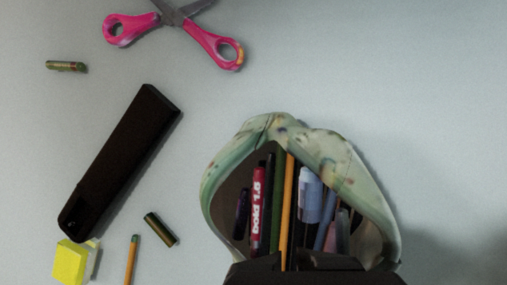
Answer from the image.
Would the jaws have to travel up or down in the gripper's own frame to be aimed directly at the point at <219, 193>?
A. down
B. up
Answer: B.
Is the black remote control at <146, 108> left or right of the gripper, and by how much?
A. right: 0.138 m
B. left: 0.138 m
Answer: B.
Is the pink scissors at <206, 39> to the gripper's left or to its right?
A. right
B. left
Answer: B.
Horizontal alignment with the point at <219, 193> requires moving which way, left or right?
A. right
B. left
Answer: B.
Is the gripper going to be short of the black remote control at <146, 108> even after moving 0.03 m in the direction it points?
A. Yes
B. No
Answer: A.
